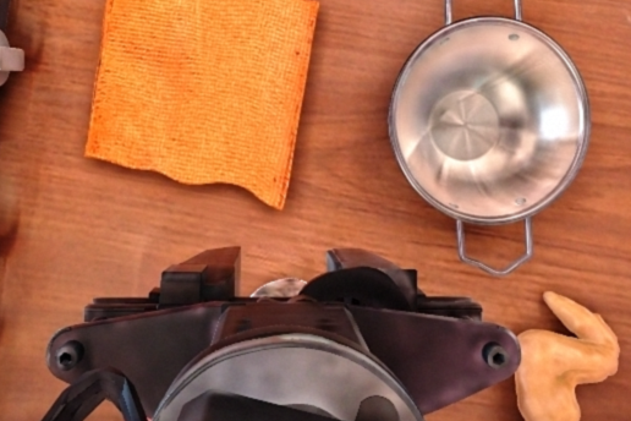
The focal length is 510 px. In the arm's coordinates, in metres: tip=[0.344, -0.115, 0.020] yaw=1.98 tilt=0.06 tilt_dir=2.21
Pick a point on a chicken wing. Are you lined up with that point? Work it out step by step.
Chicken wing: at (552, 400)
Going straight down, the gripper lands at: (268, 240)
Gap right in the picture ~ 0.140 m
Gap up in the picture ~ -0.078 m
Picture right, in the arm's axes = (cos(yaw), sin(yaw)) = (cos(1.98), sin(1.98)) = (-0.398, 0.917)
Picture up, in the arm's axes = (-sin(yaw), cos(yaw)) = (-0.917, -0.398)
Move = gap right * picture right + gap up * picture up = 0.140 * (-0.398, 0.917) + (-0.078) * (-0.917, -0.398) = (0.016, 0.159) m
Goal = tip + move = (0.344, -0.115) + (0.016, 0.159) = (0.360, 0.044) m
Length of the move = sqrt(0.016**2 + 0.159**2) = 0.160 m
Lined up (within 0.02 m)? 0.160 >= 0.02, so no
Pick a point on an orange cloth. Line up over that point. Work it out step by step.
Orange cloth: at (187, 65)
Going straight down, the gripper lands at: (268, 240)
Gap right in the picture ~ -0.041 m
Gap up in the picture ~ 0.089 m
Picture right, in the arm's axes = (cos(yaw), sin(yaw)) = (cos(1.98), sin(1.98)) = (-0.398, 0.917)
Picture up, in the arm's axes = (-sin(yaw), cos(yaw)) = (-0.917, -0.398)
Move = gap right * picture right + gap up * picture up = -0.041 * (-0.398, 0.917) + 0.089 * (-0.917, -0.398) = (-0.065, -0.073) m
Goal = tip + move = (0.344, -0.115) + (-0.065, -0.073) = (0.279, -0.188) m
Length of the move = sqrt((-0.065)**2 + (-0.073)**2) = 0.098 m
Lined up already (within 0.02 m)? 0.098 >= 0.02, so no
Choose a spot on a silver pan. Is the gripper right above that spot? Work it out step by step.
Silver pan: at (488, 107)
Going straight down, the gripper lands at: (268, 240)
Gap right in the picture ~ 0.118 m
Gap up in the picture ~ 0.070 m
Picture right, in the arm's axes = (cos(yaw), sin(yaw)) = (cos(1.98), sin(1.98)) = (-0.398, 0.917)
Picture up, in the arm's axes = (-sin(yaw), cos(yaw)) = (-0.917, -0.398)
Move = gap right * picture right + gap up * picture up = 0.118 * (-0.398, 0.917) + 0.070 * (-0.917, -0.398) = (-0.111, 0.080) m
Goal = tip + move = (0.344, -0.115) + (-0.111, 0.080) = (0.233, -0.035) m
Length of the move = sqrt((-0.111)**2 + 0.080**2) = 0.137 m
Lined up (within 0.02 m)? 0.137 >= 0.02, so no
